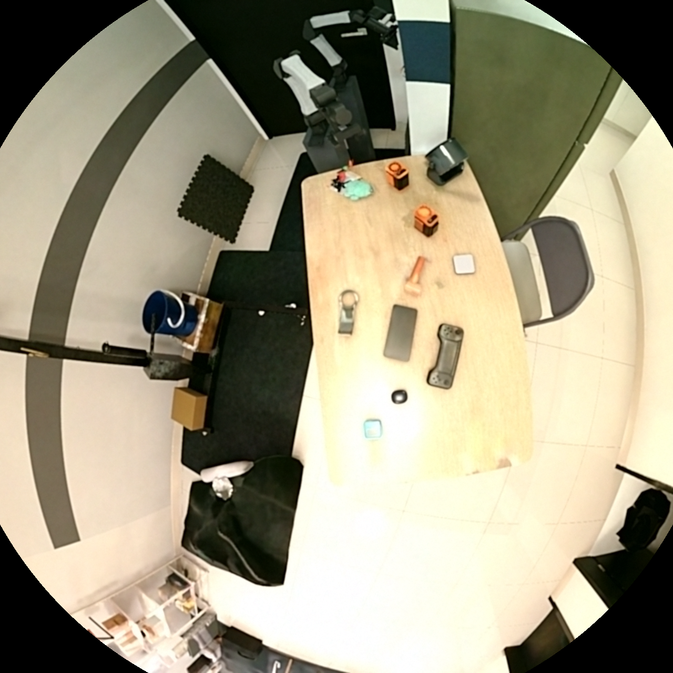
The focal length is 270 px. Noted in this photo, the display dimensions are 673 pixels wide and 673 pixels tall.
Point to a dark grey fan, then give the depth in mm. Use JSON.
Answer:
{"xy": [443, 160], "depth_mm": 714}

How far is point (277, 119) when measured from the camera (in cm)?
183.9

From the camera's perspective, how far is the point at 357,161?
1641mm

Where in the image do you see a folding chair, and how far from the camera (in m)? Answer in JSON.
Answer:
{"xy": [561, 239], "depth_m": 0.737}

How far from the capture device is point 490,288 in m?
0.764

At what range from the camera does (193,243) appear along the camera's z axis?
68.71 inches

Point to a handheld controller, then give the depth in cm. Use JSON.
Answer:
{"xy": [440, 372], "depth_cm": 74.2}

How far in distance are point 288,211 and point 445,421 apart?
6.035ft

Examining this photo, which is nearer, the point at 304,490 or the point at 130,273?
the point at 130,273

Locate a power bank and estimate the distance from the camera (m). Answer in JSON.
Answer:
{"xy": [403, 348], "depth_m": 0.805}

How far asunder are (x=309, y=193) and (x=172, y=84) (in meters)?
1.531

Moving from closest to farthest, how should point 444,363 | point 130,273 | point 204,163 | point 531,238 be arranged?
point 444,363 < point 130,273 < point 531,238 < point 204,163

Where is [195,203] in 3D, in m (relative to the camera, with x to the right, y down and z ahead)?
(-1.040, -0.978, 1.598)

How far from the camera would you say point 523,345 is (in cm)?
71.4

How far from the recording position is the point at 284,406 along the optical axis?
1.695 meters

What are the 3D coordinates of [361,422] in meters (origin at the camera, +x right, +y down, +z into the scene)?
(0.080, 0.276, 0.821)

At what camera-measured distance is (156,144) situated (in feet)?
3.712

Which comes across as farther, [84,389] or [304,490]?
[304,490]

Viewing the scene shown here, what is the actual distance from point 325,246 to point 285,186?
56.46 inches

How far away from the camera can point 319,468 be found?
1.586 meters

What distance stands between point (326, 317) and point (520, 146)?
1.076 m
